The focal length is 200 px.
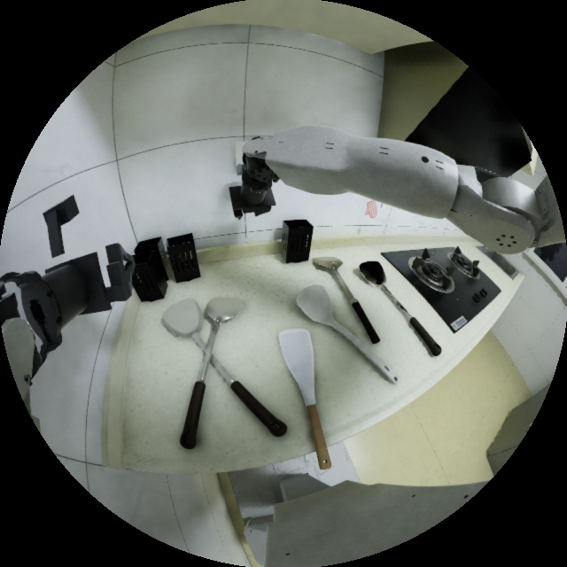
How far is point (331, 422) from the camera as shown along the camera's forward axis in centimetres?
28.7

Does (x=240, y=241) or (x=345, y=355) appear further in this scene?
(x=240, y=241)

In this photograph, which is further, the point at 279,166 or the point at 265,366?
the point at 265,366

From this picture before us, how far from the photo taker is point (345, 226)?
0.712m

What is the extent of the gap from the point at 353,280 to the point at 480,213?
45.8 cm

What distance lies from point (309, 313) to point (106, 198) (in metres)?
0.588

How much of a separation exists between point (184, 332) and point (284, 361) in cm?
23.8

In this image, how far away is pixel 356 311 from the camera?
1.581ft

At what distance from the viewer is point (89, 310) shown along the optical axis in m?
0.146

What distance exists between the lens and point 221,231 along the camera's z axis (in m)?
0.588

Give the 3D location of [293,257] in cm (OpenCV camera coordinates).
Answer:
(3.3, -8.4, 62.8)

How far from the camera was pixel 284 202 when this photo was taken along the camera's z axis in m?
0.586

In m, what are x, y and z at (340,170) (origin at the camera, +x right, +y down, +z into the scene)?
(0.076, -0.150, 0.224)

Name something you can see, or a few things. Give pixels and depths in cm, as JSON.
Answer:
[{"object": "black gas hob", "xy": [482, 292], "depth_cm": 56.0}, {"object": "white spatula", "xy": [303, 361], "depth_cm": 38.0}, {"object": "pan support", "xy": [447, 281], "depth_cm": 54.8}, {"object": "steel spatula", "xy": [225, 311], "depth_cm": 44.0}, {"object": "black utensil holder", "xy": [180, 269], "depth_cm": 51.9}]

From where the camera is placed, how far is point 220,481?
0.585 meters

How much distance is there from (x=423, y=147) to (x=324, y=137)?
0.138 m

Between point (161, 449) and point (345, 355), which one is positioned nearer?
point (161, 449)

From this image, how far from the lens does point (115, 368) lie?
0.907ft
